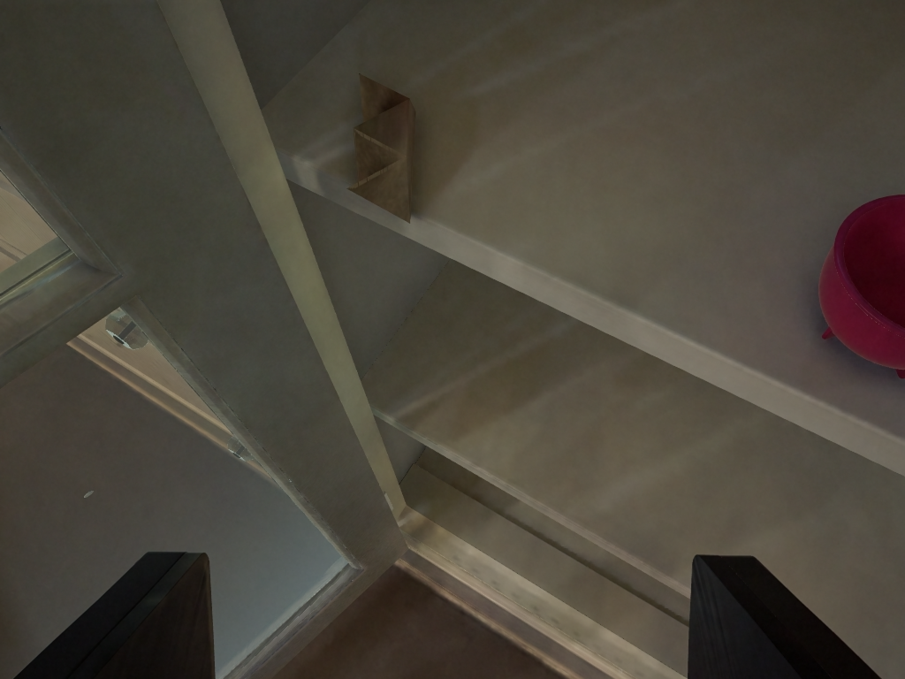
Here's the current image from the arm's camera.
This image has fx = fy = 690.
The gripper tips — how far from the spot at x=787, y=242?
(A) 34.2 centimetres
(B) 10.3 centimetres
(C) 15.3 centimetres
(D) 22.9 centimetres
(D) 22.9 centimetres
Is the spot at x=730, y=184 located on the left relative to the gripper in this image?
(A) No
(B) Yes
(A) No
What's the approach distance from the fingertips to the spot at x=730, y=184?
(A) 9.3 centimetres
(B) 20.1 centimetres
(B) 20.1 centimetres
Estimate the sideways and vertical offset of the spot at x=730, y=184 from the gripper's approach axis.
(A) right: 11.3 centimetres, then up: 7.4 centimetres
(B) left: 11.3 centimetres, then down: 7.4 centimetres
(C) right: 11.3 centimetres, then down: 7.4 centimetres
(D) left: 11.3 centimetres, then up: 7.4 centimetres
(A) right: 11.3 centimetres, then up: 7.4 centimetres
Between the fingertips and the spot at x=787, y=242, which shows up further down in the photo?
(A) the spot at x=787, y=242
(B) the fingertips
(B) the fingertips
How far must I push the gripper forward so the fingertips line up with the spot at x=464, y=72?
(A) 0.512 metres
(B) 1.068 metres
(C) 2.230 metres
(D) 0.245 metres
(D) 0.245 metres
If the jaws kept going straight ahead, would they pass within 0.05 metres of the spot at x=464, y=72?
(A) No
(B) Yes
(A) No
